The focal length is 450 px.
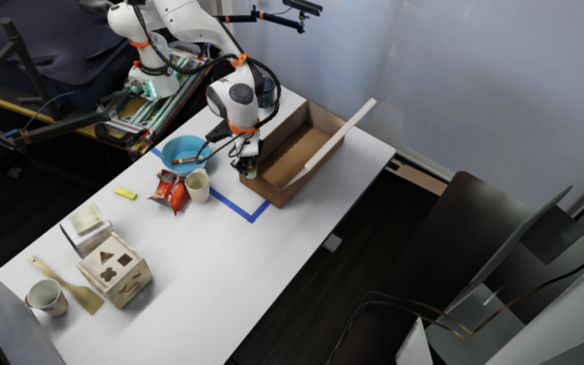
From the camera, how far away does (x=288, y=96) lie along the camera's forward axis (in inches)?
77.55

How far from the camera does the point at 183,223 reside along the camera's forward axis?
156.8 centimetres

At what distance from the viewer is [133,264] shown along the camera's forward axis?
131.5 centimetres

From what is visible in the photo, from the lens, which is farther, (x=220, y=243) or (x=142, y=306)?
(x=220, y=243)

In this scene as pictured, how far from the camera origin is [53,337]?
132.0 cm

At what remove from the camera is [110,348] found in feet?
4.300

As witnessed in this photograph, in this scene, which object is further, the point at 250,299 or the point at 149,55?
the point at 149,55

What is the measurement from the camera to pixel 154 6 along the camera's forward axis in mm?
1484

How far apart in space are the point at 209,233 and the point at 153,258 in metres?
0.199

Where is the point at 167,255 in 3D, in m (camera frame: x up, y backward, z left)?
(-0.241, -1.493, 0.414)

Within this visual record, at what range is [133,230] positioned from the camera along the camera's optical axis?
1542 millimetres

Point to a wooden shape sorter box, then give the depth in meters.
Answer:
(123,291), 1.338 meters

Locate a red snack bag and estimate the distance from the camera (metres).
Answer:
(177, 195), 1.558 metres

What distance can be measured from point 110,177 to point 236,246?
1.122 meters

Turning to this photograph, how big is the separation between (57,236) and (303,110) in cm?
100.4

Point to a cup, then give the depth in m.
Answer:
(47, 300), 1.363 m

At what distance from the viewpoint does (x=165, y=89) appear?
181.3 cm

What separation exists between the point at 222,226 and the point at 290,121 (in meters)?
0.495

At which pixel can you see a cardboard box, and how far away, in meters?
(295,153), 1.776 meters

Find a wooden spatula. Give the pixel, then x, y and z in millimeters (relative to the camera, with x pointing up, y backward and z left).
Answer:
(86, 297), at (-356, -1389, 635)

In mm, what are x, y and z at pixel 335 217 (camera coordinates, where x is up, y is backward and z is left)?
(-126, -1614, -154)

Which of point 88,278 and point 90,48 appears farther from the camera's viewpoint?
point 90,48
